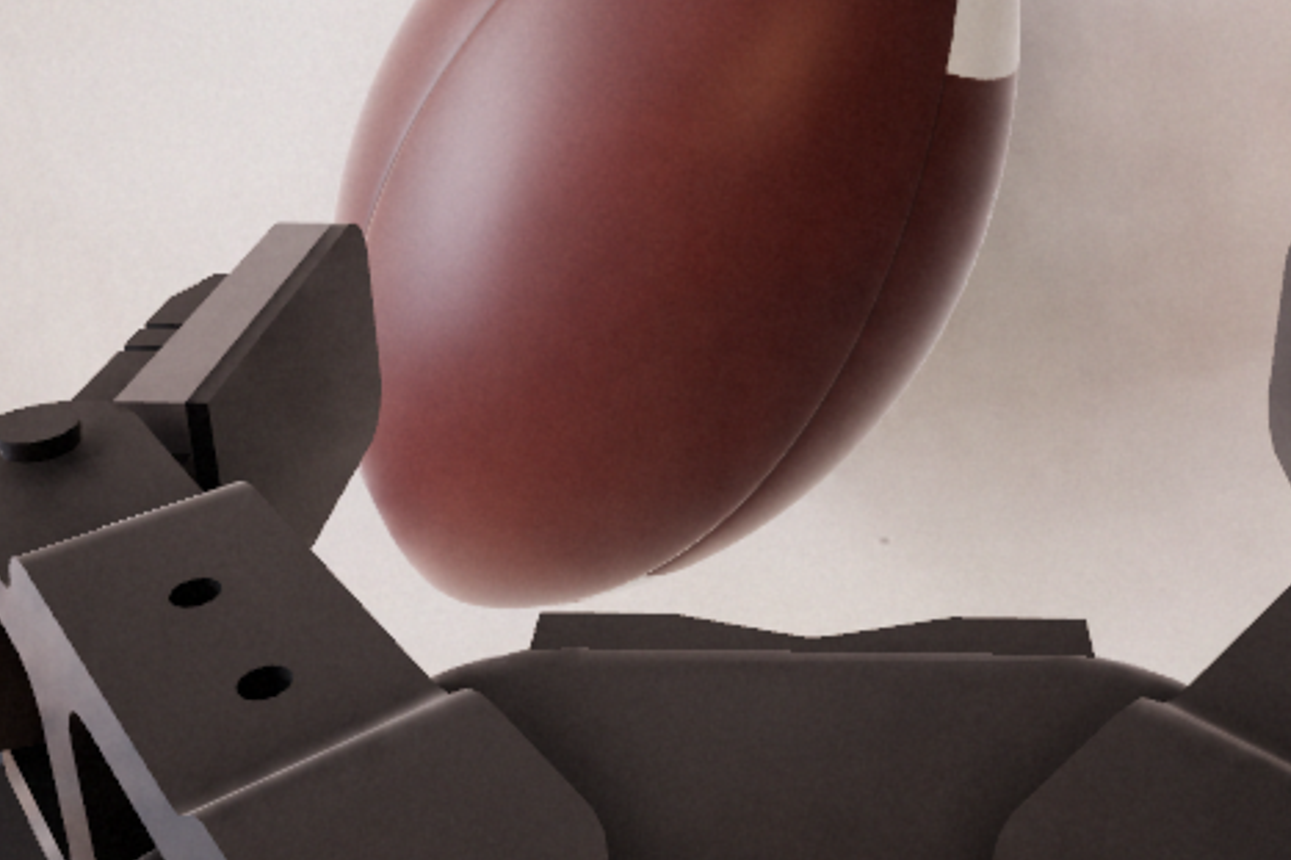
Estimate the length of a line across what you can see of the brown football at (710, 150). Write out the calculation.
Real size ≈ 14.8 cm
Edges: (337, 188), (1011, 120)
Size in pixels = √((1011 − 337)² + (188 − 120)²) = 677 px
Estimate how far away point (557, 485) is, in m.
0.337
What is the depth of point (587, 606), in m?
0.519
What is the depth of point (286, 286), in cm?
12.7
